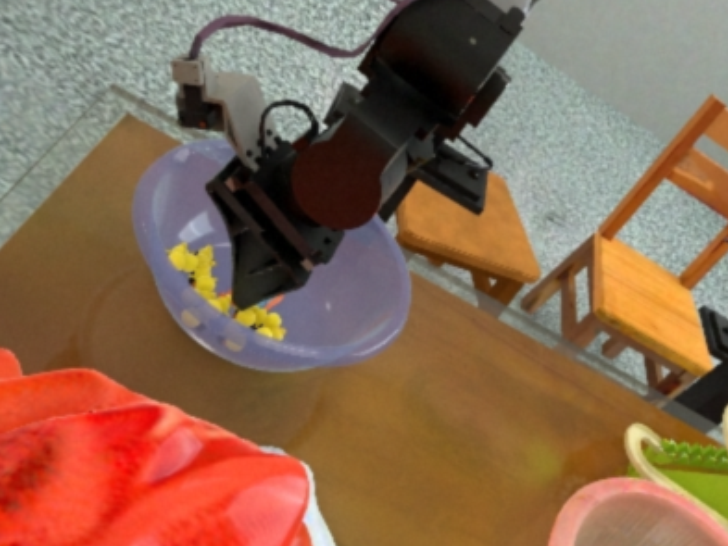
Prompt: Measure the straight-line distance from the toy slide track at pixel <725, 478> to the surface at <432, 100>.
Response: 0.472 m

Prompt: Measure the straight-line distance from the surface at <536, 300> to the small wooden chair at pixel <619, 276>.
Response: 0.272 m

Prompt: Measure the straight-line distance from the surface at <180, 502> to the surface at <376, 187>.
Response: 0.217 m

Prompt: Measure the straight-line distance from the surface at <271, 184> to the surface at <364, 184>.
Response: 0.124 m

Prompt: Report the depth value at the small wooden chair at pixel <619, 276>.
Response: 1.512 m

